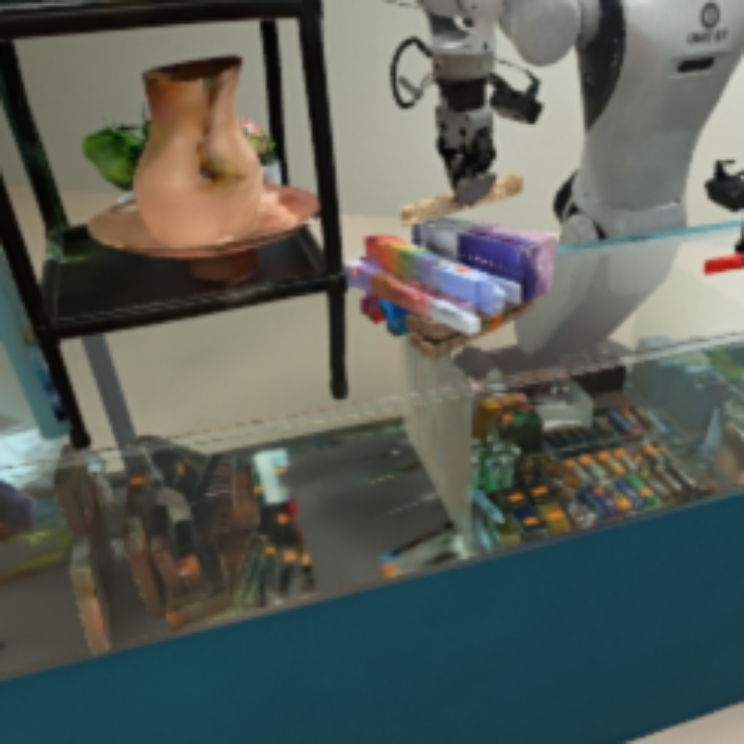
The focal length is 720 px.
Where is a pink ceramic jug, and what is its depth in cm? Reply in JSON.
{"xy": [192, 204], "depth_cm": 71.6}
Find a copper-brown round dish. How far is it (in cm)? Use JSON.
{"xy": [228, 261], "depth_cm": 77.7}
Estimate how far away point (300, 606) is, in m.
0.96
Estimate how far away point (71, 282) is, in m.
0.81
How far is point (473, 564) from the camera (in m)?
1.02
